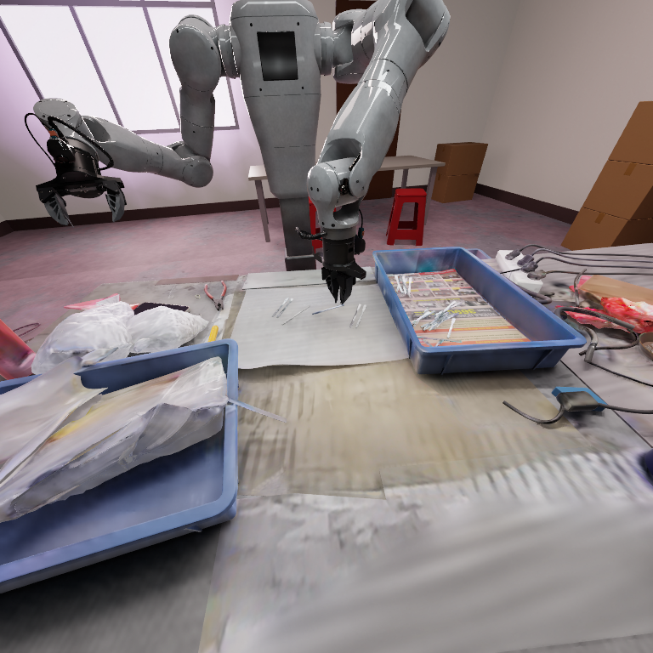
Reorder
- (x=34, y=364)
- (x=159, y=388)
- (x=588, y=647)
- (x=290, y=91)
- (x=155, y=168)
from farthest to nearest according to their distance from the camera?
(x=155, y=168) → (x=290, y=91) → (x=34, y=364) → (x=159, y=388) → (x=588, y=647)

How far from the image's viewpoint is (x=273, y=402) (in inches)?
18.21

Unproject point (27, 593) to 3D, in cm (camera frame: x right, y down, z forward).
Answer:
(-32.7, 29.3, 28.2)

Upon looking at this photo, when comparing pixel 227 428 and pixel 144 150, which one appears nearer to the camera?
pixel 227 428

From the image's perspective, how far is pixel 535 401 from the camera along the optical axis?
44.5 cm

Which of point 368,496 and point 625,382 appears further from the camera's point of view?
point 625,382

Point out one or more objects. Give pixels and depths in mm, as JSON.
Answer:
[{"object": "printed sheet", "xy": [483, 322], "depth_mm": 606}, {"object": "blue crate", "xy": [554, 347], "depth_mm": 445}, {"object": "cable", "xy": [624, 324], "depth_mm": 533}, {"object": "light gray sheet", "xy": [303, 343], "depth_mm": 580}]

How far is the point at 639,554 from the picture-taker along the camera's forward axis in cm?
28.8

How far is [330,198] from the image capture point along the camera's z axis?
449mm

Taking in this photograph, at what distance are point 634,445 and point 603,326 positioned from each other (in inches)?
11.95

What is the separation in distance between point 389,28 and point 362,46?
0.635 ft

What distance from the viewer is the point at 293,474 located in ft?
1.204

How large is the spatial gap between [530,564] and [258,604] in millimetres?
299

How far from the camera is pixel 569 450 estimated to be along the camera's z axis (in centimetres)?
37.9

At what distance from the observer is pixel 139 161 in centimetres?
69.7

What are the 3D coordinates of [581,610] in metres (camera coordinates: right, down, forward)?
(0.255, 0.284, 0.258)

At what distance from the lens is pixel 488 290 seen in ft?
2.200

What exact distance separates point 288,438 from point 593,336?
63.3 cm
